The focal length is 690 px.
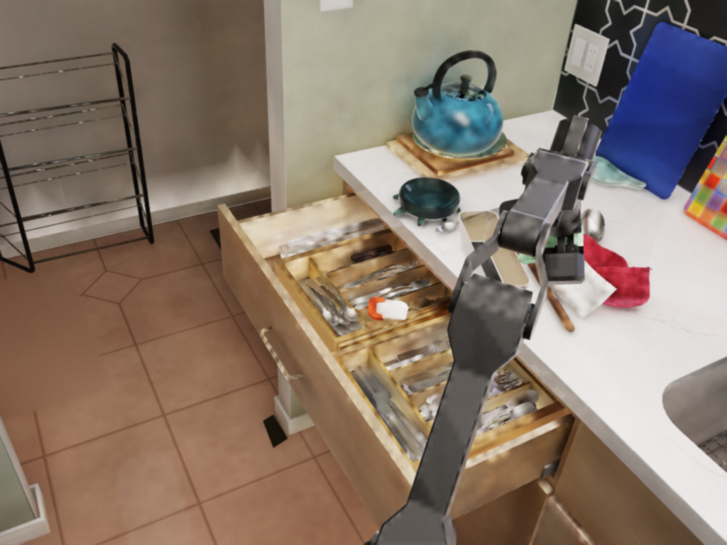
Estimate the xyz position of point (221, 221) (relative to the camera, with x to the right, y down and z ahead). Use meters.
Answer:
(-0.306, -0.111, 1.485)

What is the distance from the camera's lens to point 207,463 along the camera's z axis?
1990 mm

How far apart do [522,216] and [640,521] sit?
1.901 ft

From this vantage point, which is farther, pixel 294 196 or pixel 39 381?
pixel 39 381

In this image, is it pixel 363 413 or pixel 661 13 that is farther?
pixel 661 13

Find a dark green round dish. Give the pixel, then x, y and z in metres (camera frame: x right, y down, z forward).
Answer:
(430, 201), at (0.137, -0.146, 1.404)

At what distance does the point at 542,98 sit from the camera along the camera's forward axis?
71.13 inches

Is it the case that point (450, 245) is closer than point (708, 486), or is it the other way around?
point (708, 486)

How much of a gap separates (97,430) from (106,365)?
0.28 m

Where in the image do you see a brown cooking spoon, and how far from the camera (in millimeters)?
[554, 301], 1185 millimeters

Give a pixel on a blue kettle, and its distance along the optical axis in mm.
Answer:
(448,117), 1473 mm

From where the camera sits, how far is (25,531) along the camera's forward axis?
68.74 inches

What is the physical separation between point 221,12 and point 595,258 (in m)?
1.88

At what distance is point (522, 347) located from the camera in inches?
44.13

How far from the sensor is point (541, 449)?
1117mm

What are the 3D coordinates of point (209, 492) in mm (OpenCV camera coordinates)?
(-428, 612, 1914)

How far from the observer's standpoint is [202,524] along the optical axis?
1835 millimetres

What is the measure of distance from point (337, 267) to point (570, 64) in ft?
2.60

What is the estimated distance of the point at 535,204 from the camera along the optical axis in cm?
72.0

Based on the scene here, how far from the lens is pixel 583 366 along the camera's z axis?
107.8cm
